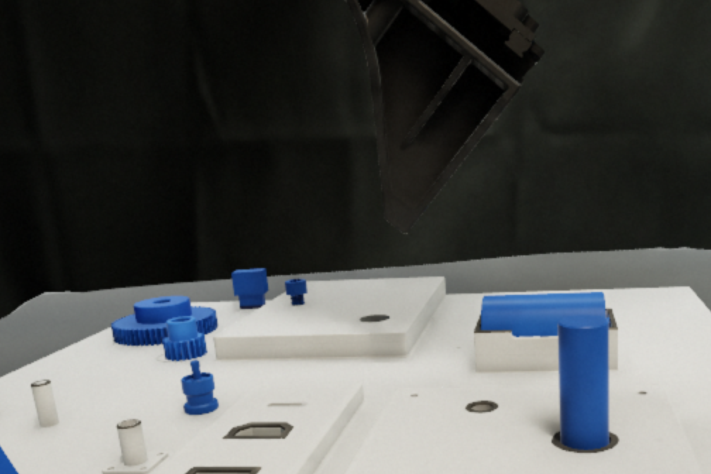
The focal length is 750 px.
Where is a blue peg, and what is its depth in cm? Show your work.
Position in the image: (581, 380)
Opposite edges: (583, 314), (583, 449)
Size in the image = 449 - 314 = 135 px
Real size ~ 4.4 cm
Distance from the camera = focal length * real size / size in the image = 750 * 4.4 / 135 = 24.4 cm
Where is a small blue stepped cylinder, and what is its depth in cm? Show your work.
Position in the image: (199, 384)
Opposite edges: (196, 359), (201, 414)
Size in the image = sqrt((201 - 196)**2 + (414 - 359)**2) = 55 px
Real size ~ 2.4 cm
Distance from the camera = focal length * real size / size in the image = 750 * 2.4 / 55 = 32.7 cm
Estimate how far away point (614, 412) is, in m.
0.27
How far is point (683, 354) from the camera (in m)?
0.36
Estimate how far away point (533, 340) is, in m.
0.35
